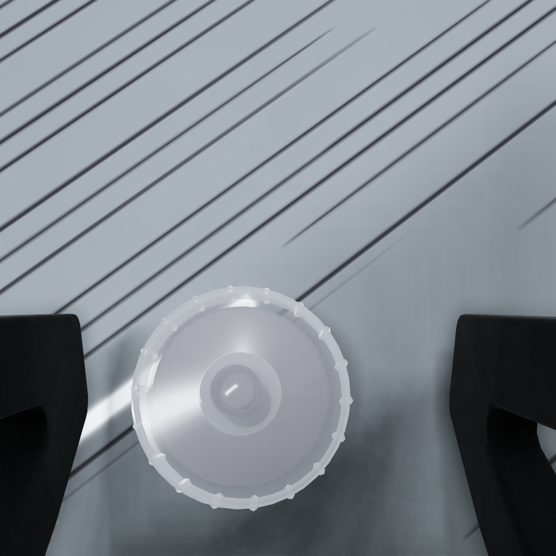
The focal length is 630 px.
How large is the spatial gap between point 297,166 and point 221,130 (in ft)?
0.047

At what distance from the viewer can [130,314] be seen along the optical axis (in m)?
0.100

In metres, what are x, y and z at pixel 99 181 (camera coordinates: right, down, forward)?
(-0.030, -0.016, 0.104)

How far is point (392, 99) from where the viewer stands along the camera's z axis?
0.108 meters

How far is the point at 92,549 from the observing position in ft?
0.303

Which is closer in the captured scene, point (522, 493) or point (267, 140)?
point (522, 493)

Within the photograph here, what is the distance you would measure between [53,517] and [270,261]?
0.048 m

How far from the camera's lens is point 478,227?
103mm

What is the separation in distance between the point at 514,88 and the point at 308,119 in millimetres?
36

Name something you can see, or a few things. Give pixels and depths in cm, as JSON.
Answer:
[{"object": "translucent round cap", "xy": [227, 365], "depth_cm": 7.4}]

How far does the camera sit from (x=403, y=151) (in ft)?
0.348

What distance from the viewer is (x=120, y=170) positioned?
0.105 metres

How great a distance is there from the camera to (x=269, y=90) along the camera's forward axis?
10.8 cm

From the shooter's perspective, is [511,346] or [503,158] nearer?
[511,346]

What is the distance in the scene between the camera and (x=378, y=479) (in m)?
0.095

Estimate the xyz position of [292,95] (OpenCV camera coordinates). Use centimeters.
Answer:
(0.3, -3.1, 10.8)
